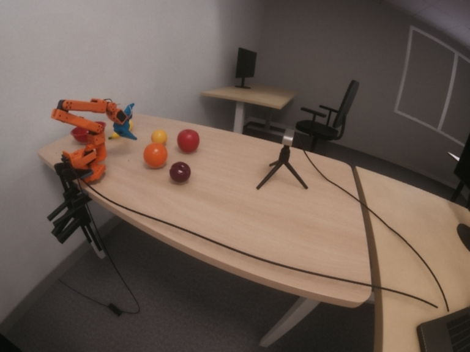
**how far between the red apple @ <185, 143> and the plum @ <181, 168>**
about 162 mm

**How broad is the plum?**
about 54 mm

**Need to know the nearer one: the orange fruit or the red apple @ <185, 143>.**
the orange fruit

**In the real world, how wide is the red apple @ <185, 143>?**
about 73 mm

**Quick one: depth of the plum?**
about 489 mm

